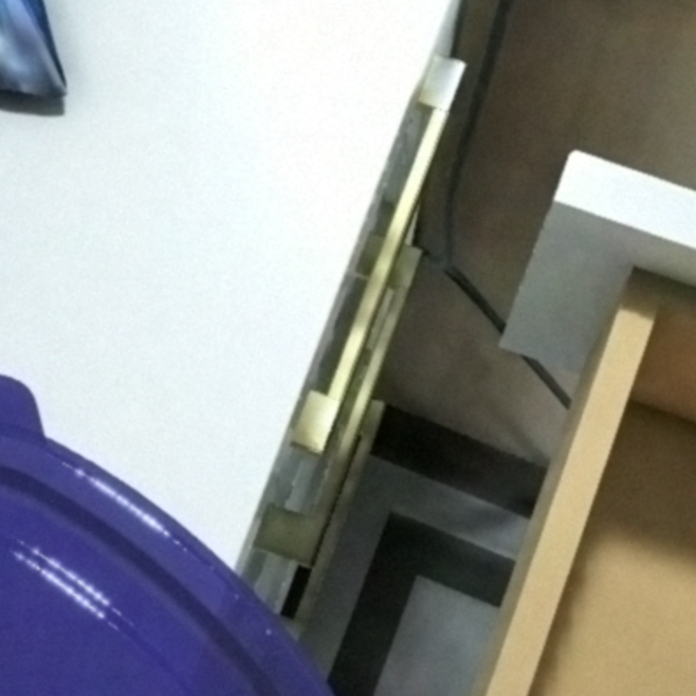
The picture puts pixel (276, 549) at a depth of 107 cm.
The picture puts pixel (507, 425) at a depth of 166 cm.
The picture puts pixel (114, 440) at a depth of 69 cm.
The picture puts pixel (214, 56) at a depth of 72 cm.
